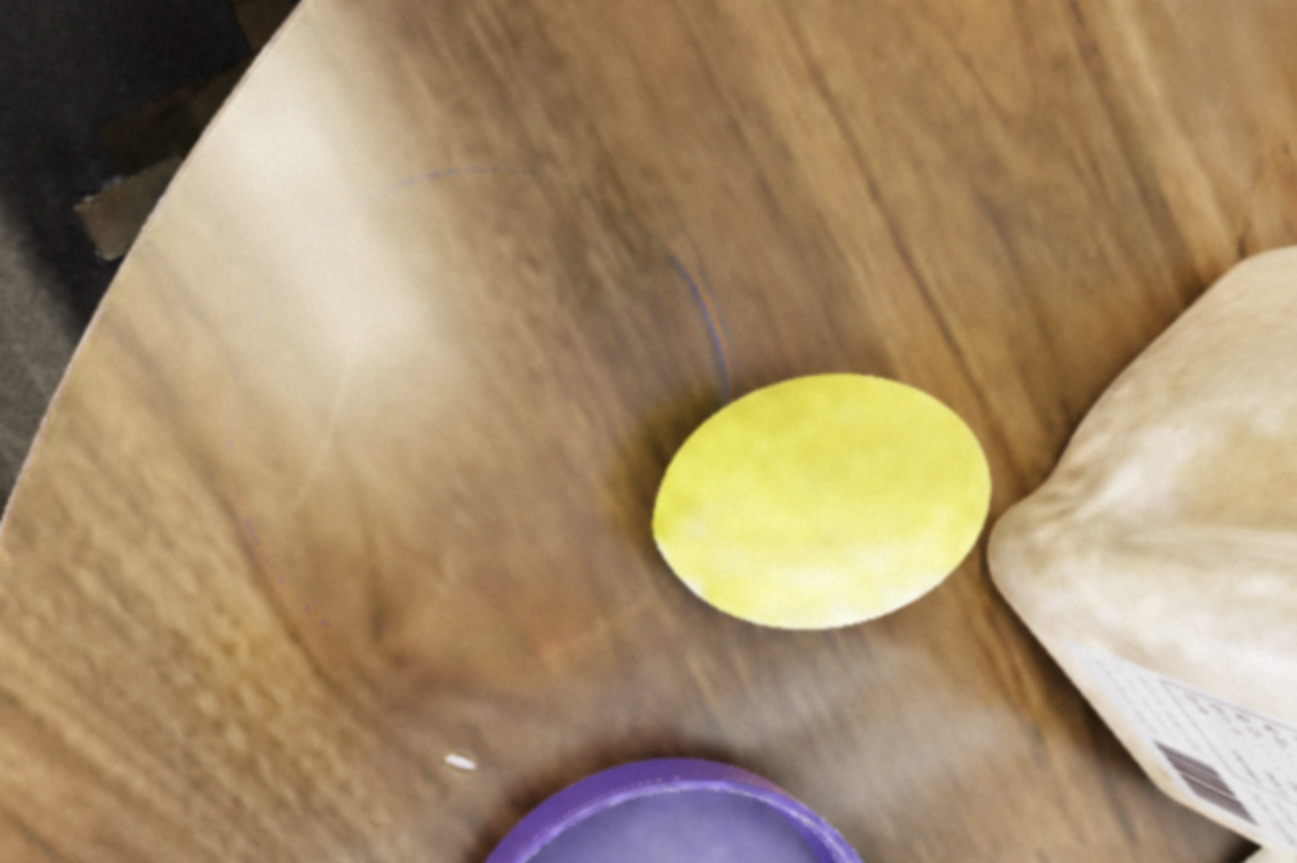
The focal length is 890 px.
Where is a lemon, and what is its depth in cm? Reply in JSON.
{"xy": [776, 502], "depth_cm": 14.4}
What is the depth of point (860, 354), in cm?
18.7
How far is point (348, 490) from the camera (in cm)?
17.4
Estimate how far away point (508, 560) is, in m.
0.180
